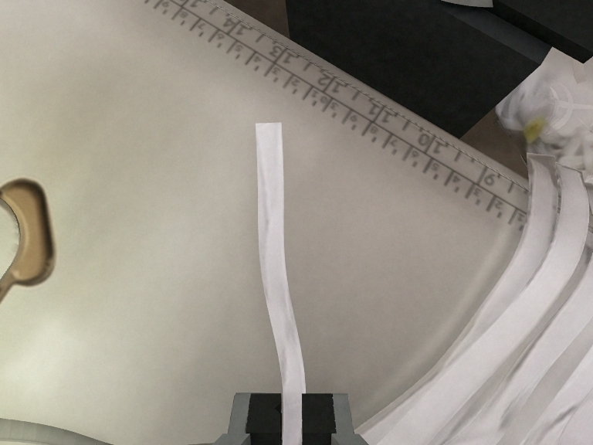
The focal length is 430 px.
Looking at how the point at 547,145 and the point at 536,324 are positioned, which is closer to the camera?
the point at 536,324

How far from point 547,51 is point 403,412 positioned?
16.6cm

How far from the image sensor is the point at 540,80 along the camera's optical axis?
0.428 m

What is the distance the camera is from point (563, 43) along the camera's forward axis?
0.184m

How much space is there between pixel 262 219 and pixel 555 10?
0.156 m

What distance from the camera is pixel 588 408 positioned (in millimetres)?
156

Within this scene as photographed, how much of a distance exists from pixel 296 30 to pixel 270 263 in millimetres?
211

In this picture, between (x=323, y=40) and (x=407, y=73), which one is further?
(x=323, y=40)

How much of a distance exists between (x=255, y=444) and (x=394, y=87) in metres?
0.236

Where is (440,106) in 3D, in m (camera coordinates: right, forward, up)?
(0.091, 0.272, 0.074)

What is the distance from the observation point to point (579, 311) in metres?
0.161

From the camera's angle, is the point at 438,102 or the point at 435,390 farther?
the point at 438,102

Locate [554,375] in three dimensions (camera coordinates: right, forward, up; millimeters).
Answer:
(97, 161, -57)

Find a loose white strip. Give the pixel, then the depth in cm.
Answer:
(272, 212), 14.0 cm

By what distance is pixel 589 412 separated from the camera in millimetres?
155

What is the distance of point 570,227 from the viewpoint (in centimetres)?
17.2

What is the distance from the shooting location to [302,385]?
135mm

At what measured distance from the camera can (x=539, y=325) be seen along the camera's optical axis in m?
0.166
